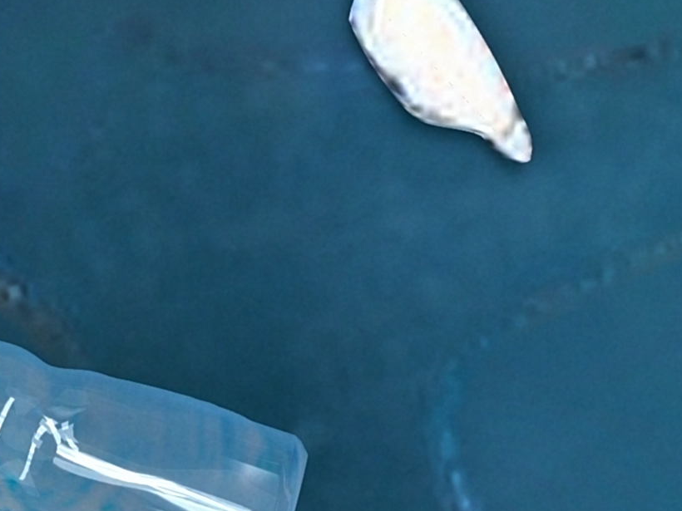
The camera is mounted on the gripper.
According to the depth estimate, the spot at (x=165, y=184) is 32cm from the camera.
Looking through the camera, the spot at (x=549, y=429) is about 33cm away.
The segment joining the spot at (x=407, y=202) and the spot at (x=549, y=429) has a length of 10cm.
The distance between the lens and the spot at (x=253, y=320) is 32cm.
